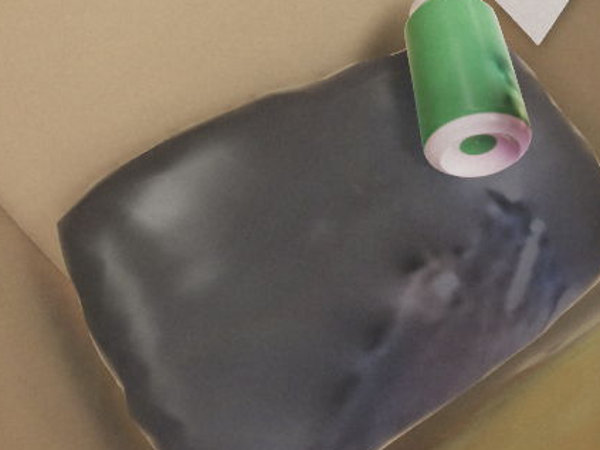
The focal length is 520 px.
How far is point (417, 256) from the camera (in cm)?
29.3
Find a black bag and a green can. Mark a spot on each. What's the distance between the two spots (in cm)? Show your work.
Black bag: at (212, 276), depth ≈ 26.6 cm
Green can: at (484, 87), depth ≈ 27.3 cm
Gap in the image plane ≈ 18.0 cm
Depth gap = 27.3 - 26.6 = 0.7 cm
Total distance = sqrt(gap in the image plane^2 + depth gap^2) = sqrt(18.0^2 + 0.7^2) = 18.0 cm
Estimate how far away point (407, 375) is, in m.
0.264
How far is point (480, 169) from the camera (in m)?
0.311
